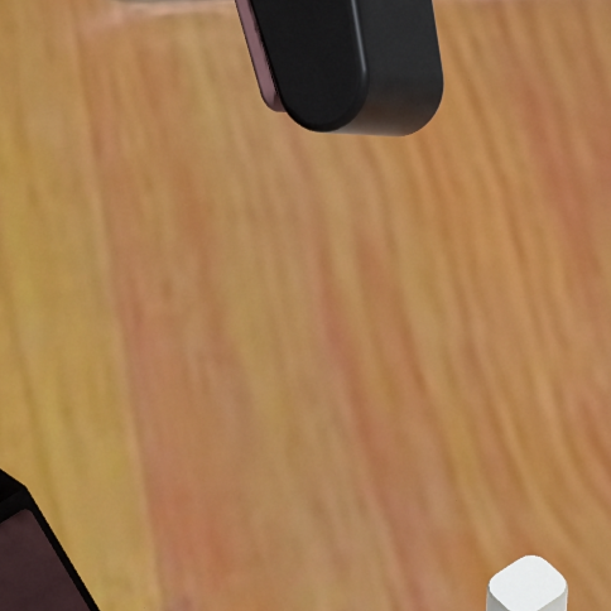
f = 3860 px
Pixel (371, 18) is at a depth of 0.560 meters.
Pixel (13, 520) lies at roughly 0.693 meters from the camera.
Between pixel (327, 14) and pixel (75, 583), the one closer to the camera is pixel (327, 14).
Weighing pixel (9, 557) against pixel (376, 11) for camera distance, the nearer is pixel (376, 11).
